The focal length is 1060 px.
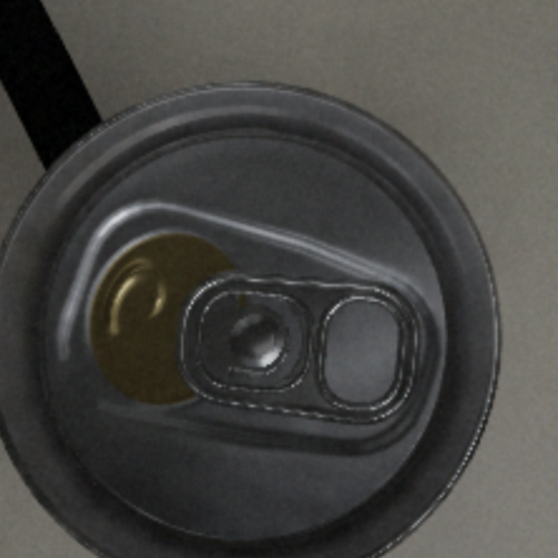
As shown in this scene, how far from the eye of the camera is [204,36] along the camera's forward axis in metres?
0.27

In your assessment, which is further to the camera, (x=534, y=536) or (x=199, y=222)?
(x=534, y=536)

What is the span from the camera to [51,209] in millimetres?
116

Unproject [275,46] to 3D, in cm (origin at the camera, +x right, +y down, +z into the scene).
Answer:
(-0.1, -6.0, 27.2)

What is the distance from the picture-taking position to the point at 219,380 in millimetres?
114

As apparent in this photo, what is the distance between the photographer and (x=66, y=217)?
11.8 cm

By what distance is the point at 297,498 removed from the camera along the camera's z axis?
113 mm

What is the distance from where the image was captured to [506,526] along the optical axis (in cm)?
25.7

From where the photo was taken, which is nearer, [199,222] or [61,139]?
[199,222]

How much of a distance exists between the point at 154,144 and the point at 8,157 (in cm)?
16.3

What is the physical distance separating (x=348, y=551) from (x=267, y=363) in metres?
0.02

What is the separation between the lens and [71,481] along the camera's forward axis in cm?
11.4

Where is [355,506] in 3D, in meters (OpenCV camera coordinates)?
(0.008, 0.024, 0.113)

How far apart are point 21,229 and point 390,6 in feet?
0.59

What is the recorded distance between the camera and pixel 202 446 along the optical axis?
11.4cm
